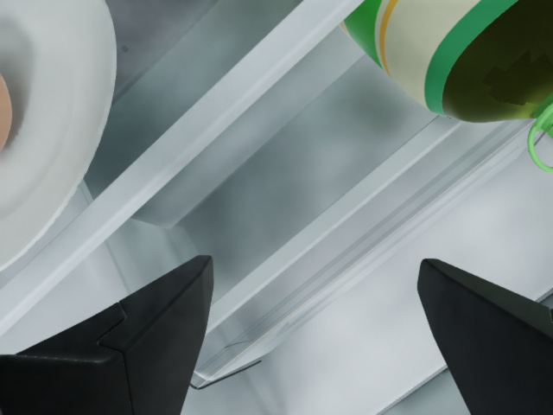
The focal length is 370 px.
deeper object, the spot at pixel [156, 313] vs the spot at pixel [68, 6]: The spot at pixel [68, 6]
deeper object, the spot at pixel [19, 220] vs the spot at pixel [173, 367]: The spot at pixel [19, 220]
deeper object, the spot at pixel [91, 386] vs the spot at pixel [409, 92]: The spot at pixel [409, 92]
